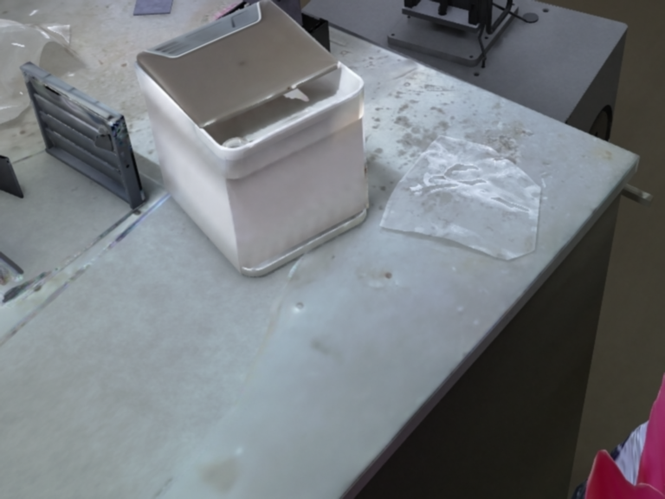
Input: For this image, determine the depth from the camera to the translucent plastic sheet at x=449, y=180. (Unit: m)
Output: The translucent plastic sheet at x=449, y=180 appears at a camera distance of 1.095 meters.
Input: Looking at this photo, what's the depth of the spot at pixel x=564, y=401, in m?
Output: The spot at pixel x=564, y=401 has a depth from the camera of 1.352 meters.
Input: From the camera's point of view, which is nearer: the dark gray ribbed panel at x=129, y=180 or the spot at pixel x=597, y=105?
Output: Of the two, the dark gray ribbed panel at x=129, y=180 and the spot at pixel x=597, y=105, the one nearest the camera is the dark gray ribbed panel at x=129, y=180.
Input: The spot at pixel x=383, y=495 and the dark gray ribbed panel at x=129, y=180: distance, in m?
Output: The estimated distance from the dark gray ribbed panel at x=129, y=180 to the spot at pixel x=383, y=495 is 0.394 meters.
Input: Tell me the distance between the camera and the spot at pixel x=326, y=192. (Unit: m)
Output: Along the camera's viewing axis, the spot at pixel x=326, y=192 is 1.040 meters out.
